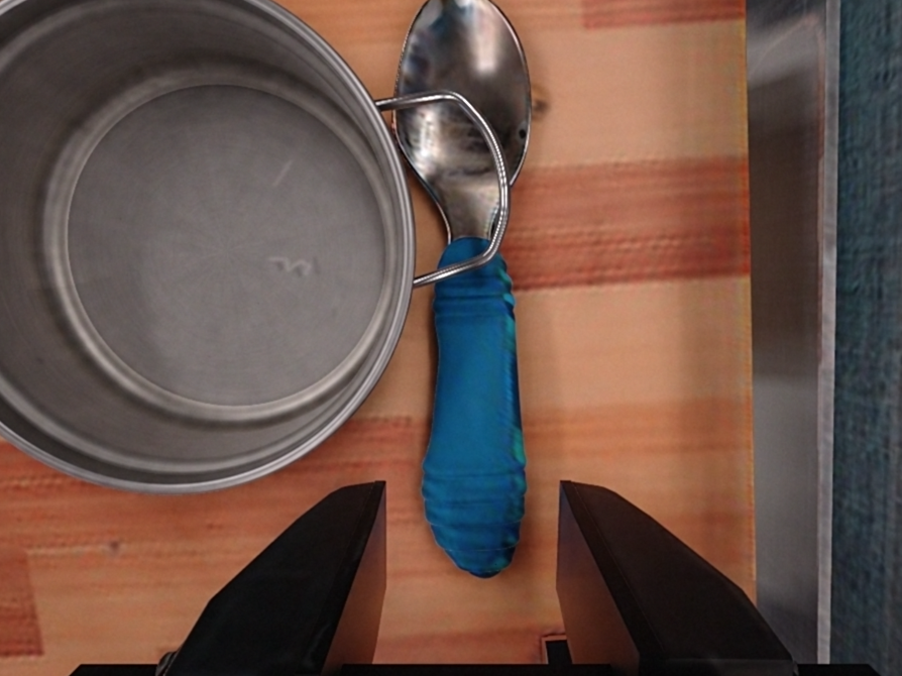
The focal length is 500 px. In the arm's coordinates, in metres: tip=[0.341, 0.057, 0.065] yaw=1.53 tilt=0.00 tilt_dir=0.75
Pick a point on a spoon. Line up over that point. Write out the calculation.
Spoon: pixel (487, 483)
Going straight down, the gripper lands at: (471, 502)
Offset right in the picture ≈ 0.004 m
Offset up in the picture ≈ 0.006 m
Picture right, in the arm's axes = (cos(yaw), sin(yaw)) = (cos(1.53), sin(1.53)) = (0.041, 0.999)
Picture up, in the arm's axes = (-sin(yaw), cos(yaw)) = (-0.999, 0.041)
Move = offset right * picture right + offset up * picture up = 0.004 * (0.041, 0.999) + 0.006 * (-0.999, 0.041) = (-0.006, 0.004) m
New position = tip + move = (0.341, 0.057) + (-0.006, 0.004) = (0.335, 0.061) m
Length of the move = sqrt((-0.006)^2 + 0.004^2) = 0.007 m
Already lined up (within 0.02 m)? 0.007 < 0.02, so yes
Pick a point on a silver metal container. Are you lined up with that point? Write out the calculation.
Silver metal container: pixel (196, 197)
Going straight down, the gripper lands at: (471, 502)
Offset right in the picture ≈ -0.068 m
Offset up in the picture ≈ 0.073 m
Picture right, in the arm's axes = (cos(yaw), sin(yaw)) = (cos(1.53), sin(1.53)) = (0.041, 0.999)
Picture up, in the arm's axes = (-sin(yaw), cos(yaw)) = (-0.999, 0.041)
Move = offset right * picture right + offset up * picture up = -0.068 * (0.041, 0.999) + 0.073 * (-0.999, 0.041) = (-0.076, -0.065) m
New position = tip + move = (0.341, 0.057) + (-0.076, -0.065) = (0.265, -0.008) m
Length of the move = sqrt((-0.076)^2 + (-0.065)^2) = 0.100 m
Lined up (within 0.02 m)? 0.100 >= 0.02, so no
